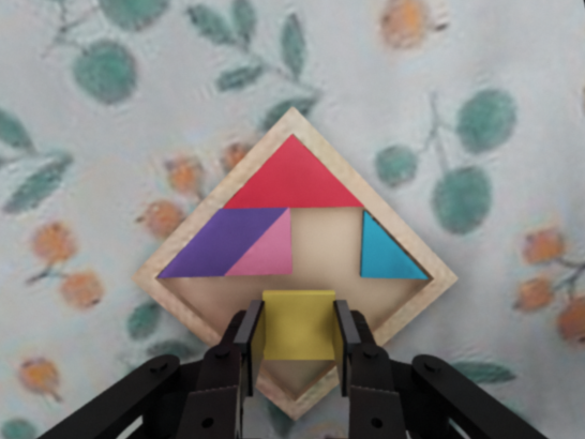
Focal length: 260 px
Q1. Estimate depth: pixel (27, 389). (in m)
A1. 0.164 metres

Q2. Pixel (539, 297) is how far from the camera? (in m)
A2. 0.139 metres

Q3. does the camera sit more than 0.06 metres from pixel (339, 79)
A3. yep

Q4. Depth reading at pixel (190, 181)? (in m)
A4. 0.138 metres

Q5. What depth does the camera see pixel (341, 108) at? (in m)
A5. 0.128 metres

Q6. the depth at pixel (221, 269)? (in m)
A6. 0.137 metres

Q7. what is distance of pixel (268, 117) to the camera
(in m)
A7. 0.131 metres

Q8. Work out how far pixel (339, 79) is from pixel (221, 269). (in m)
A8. 0.111 metres

